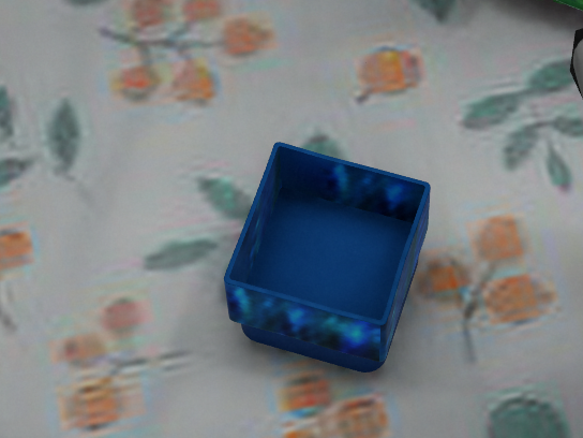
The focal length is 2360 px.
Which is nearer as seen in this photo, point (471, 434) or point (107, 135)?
point (471, 434)

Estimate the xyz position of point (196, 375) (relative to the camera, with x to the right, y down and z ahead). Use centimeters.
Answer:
(-3.6, 6.0, 90.8)

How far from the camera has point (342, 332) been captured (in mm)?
871

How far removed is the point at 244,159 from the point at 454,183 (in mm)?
85

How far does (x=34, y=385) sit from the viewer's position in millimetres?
908

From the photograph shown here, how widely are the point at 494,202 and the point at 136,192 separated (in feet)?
0.468

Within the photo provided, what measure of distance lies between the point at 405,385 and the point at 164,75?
168 millimetres

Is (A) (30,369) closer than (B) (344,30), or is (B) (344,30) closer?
(A) (30,369)

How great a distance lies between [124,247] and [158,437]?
81 millimetres

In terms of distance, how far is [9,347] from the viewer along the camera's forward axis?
91.5 centimetres

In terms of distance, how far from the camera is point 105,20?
3.211 feet

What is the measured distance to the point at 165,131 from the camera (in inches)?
37.60

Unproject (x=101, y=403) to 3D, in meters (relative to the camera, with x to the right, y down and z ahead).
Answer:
(-0.073, 0.070, 0.904)

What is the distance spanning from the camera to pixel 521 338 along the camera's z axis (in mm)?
910

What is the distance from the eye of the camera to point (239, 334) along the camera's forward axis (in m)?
0.915

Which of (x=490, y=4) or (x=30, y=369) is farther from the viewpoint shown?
(x=490, y=4)

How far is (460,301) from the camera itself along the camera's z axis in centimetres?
91.8

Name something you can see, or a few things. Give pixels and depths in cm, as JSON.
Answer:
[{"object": "blue box", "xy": [296, 294], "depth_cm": 89.9}]
